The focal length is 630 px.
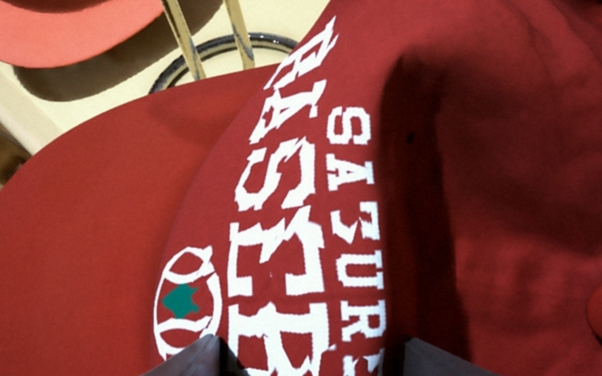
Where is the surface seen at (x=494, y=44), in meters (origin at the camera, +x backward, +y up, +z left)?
(-0.115, 0.026, -0.035)

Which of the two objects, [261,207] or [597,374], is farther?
[597,374]

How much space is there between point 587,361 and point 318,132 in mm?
86

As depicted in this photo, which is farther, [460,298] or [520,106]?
[460,298]

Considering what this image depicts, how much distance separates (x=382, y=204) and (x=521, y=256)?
0.049m

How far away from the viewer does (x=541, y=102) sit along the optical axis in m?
0.121

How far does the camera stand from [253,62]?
0.376 m

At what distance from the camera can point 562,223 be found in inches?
5.48

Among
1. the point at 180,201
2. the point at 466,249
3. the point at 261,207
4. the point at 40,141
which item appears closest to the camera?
the point at 261,207

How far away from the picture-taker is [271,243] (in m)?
0.116

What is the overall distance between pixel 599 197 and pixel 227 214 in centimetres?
7.8

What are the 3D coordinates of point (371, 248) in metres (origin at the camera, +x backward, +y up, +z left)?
(-0.110, -0.010, -0.012)

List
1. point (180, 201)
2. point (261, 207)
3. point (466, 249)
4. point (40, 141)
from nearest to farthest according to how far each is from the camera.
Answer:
point (261, 207) → point (466, 249) → point (180, 201) → point (40, 141)

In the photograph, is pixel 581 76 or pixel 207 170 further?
pixel 207 170

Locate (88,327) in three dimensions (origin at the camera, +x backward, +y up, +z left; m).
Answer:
(-0.164, -0.037, 0.056)

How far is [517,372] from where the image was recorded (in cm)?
14.8

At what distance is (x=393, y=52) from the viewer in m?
0.111

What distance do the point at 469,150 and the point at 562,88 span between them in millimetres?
21

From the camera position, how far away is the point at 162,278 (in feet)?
0.493

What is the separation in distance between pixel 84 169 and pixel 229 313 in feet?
0.298

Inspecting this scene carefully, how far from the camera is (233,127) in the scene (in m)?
0.156

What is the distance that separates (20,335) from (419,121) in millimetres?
123

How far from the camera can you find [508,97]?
0.390 feet
